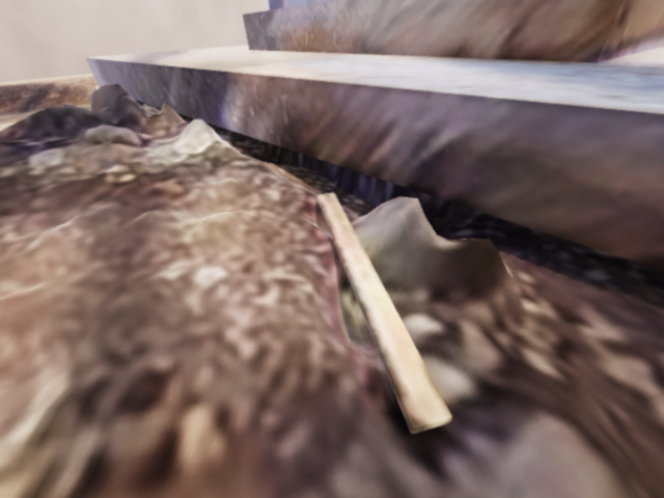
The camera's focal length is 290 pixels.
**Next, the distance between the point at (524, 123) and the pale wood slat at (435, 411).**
About 0.127 metres apart.

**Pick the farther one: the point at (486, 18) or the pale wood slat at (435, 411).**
the point at (486, 18)

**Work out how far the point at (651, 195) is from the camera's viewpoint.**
0.113 metres.

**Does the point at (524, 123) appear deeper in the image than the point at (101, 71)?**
No

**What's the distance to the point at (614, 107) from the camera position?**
Approximately 0.111 metres.

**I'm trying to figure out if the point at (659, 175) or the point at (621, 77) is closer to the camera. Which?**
It looks like the point at (659, 175) is nearer.

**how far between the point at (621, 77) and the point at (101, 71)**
Close to 0.800 metres.

